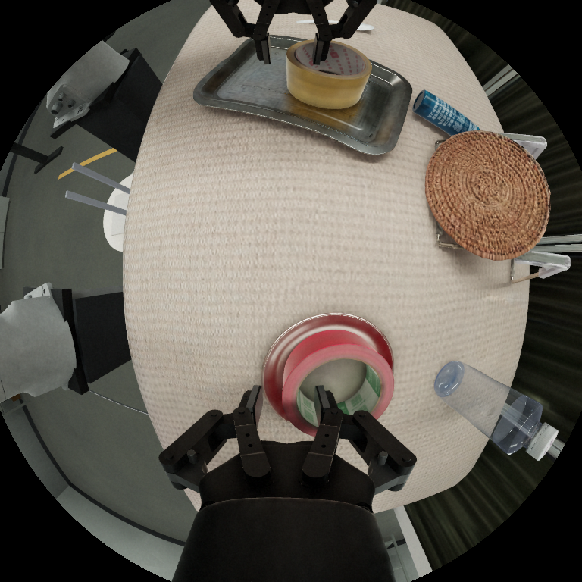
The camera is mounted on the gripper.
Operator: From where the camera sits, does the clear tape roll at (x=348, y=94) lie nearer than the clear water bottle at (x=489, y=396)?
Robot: No
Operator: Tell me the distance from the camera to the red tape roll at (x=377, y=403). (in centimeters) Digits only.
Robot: 17.0
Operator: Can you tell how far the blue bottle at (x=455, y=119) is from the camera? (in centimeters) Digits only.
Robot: 15.5
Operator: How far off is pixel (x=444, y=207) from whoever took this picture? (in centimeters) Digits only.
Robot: 18.1
